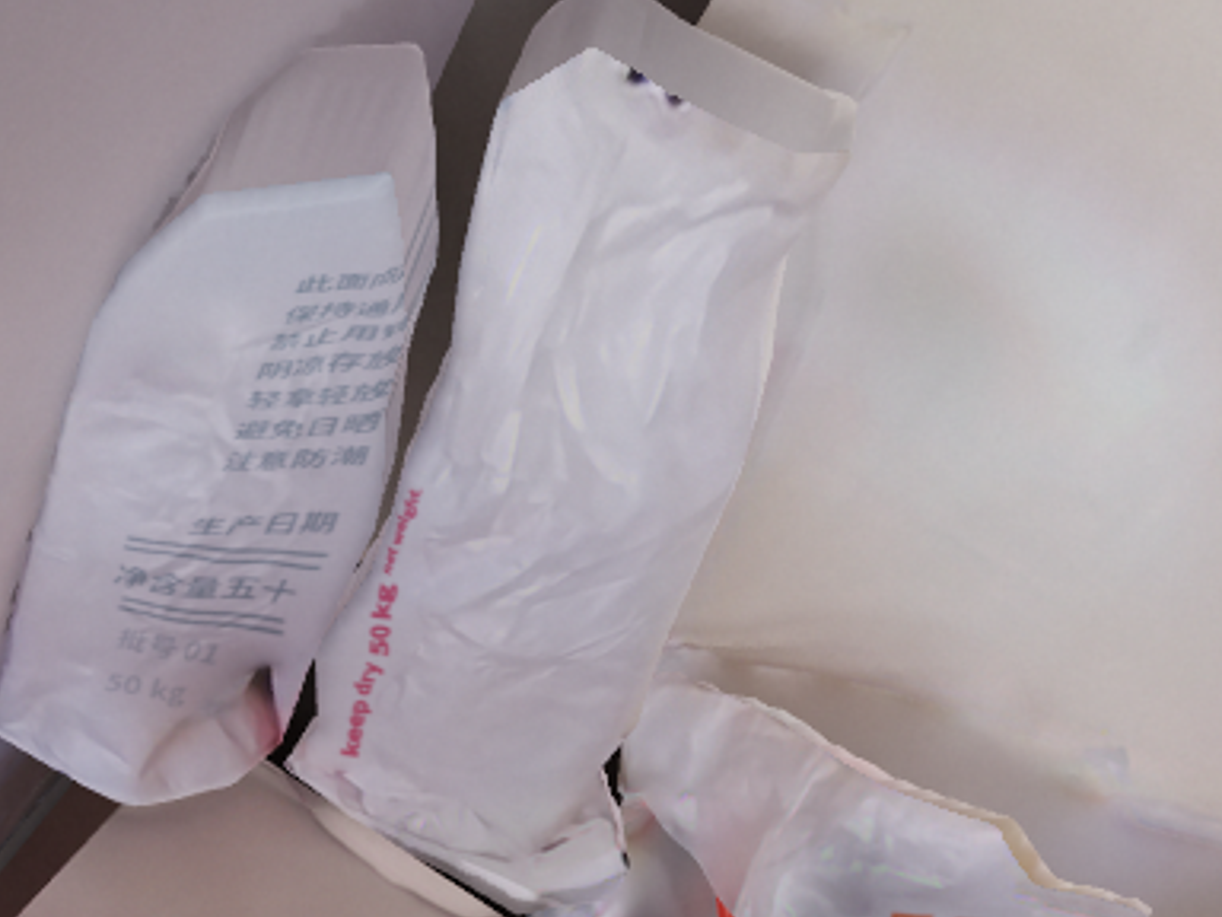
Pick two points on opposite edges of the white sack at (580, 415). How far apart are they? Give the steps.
Physical size ≈ 76.3 cm
Endpoints: (438, 868), (702, 29)
Size in the image = √((702 − 438)² + (868 − 29)²) = 880 px
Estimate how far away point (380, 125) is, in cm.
103.8
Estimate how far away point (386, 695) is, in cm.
137.0
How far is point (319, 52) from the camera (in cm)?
111.2
